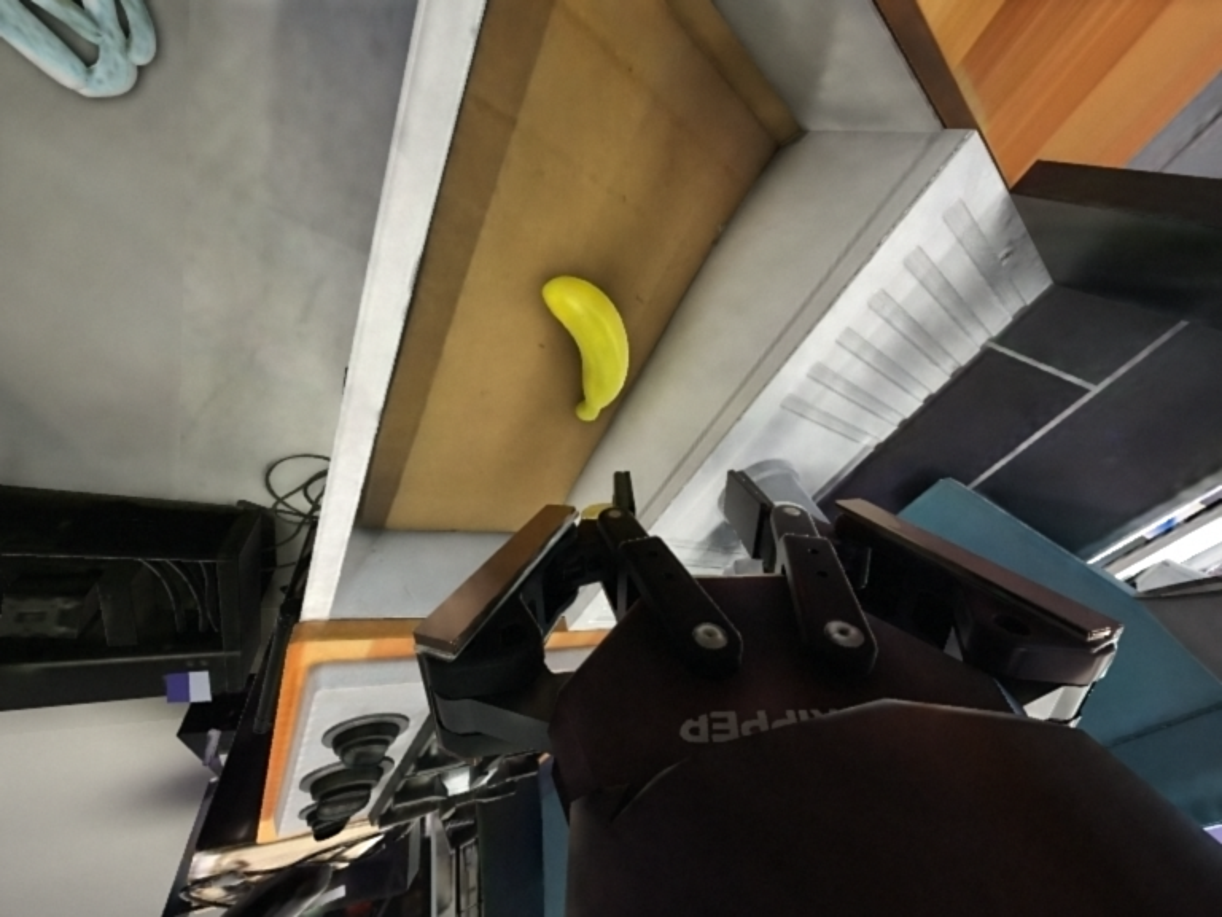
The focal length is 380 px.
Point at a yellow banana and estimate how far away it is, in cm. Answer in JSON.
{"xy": [572, 300], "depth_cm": 19.4}
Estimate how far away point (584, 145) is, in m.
0.173
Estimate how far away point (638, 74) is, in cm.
16.3
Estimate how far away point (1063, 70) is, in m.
0.125
